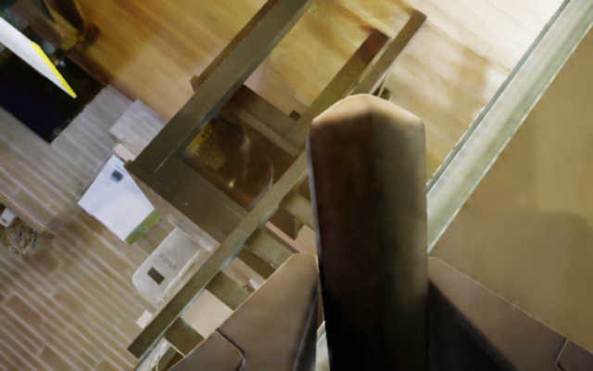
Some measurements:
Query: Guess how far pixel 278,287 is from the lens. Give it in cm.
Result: 9cm
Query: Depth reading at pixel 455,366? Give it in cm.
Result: 8cm
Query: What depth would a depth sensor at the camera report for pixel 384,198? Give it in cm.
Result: 9cm
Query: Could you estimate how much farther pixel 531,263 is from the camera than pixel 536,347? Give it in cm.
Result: 8cm
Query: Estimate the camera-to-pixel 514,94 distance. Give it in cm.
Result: 17cm
